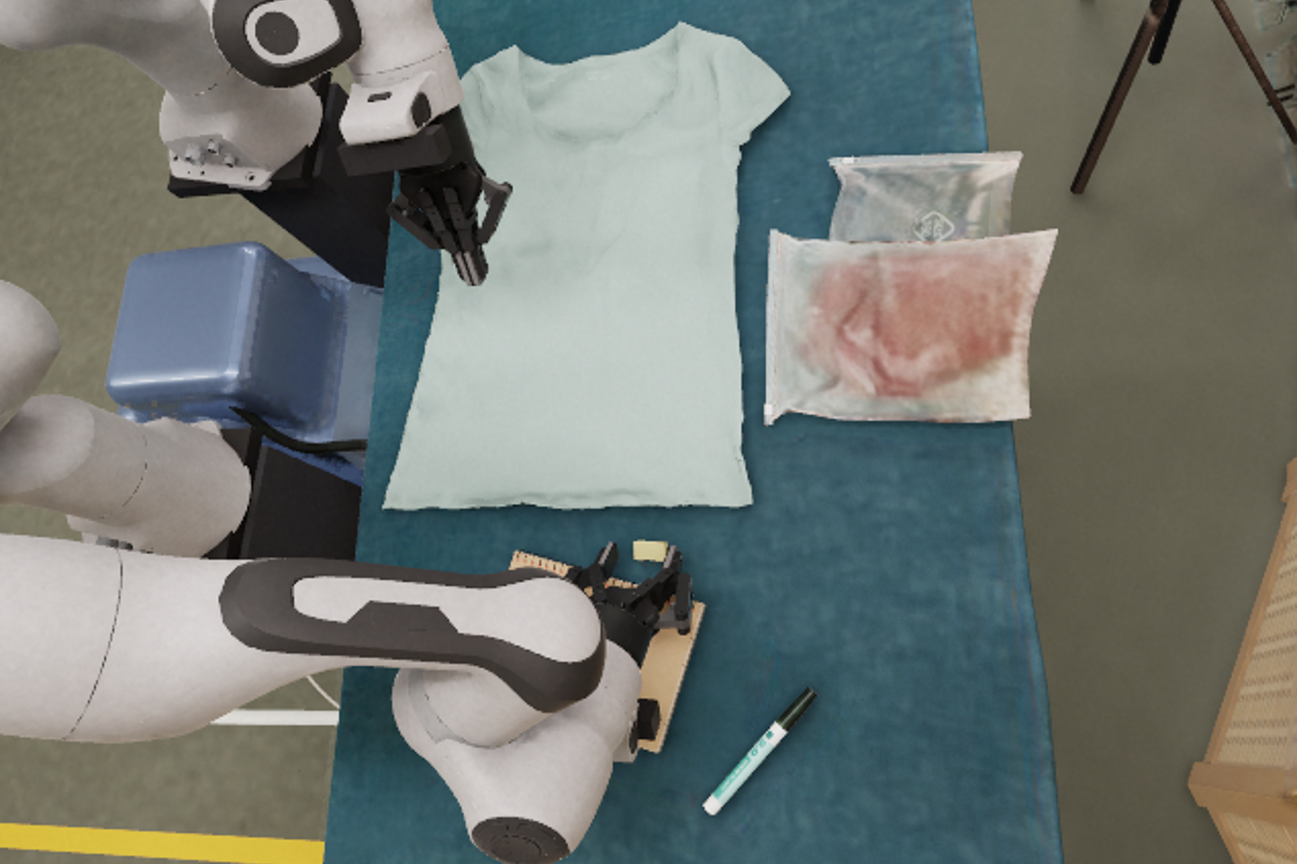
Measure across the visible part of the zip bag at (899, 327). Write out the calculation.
Real size: about 24.7 cm
Edges: (766, 327), (1028, 327)
Size in the image = 1028 - 766 = 262 px
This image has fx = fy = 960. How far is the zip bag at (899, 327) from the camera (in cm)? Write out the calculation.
Distance = focal length * real size / size in the image = 960 * 24.7 / 262 = 90.5 cm
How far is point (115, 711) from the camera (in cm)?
52.8
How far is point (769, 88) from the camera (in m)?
1.089
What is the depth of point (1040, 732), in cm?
84.4
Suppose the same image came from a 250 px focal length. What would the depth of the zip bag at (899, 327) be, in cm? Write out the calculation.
Distance = focal length * real size / size in the image = 250 * 24.7 / 262 = 23.6 cm
